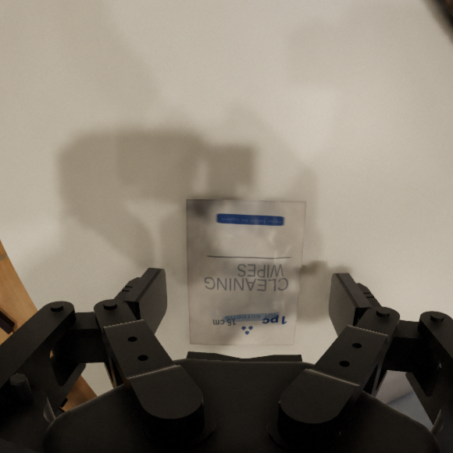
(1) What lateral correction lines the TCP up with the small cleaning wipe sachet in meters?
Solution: 0.004 metres to the left
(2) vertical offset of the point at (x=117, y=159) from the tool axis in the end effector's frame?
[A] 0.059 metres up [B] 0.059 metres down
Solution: A
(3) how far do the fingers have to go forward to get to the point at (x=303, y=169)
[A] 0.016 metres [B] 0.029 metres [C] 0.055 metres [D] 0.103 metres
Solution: A
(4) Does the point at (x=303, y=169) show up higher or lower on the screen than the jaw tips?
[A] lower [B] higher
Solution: B
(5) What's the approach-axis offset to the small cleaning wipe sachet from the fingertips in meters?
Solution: 0.014 metres
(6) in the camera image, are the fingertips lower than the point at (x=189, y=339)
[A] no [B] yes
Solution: A
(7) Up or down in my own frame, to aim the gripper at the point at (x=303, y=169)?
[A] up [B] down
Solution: A
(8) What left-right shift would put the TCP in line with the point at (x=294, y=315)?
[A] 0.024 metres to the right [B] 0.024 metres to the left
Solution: A
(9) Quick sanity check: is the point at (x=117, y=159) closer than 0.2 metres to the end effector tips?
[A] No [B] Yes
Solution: B
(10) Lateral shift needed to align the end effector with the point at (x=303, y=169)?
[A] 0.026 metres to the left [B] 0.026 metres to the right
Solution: B
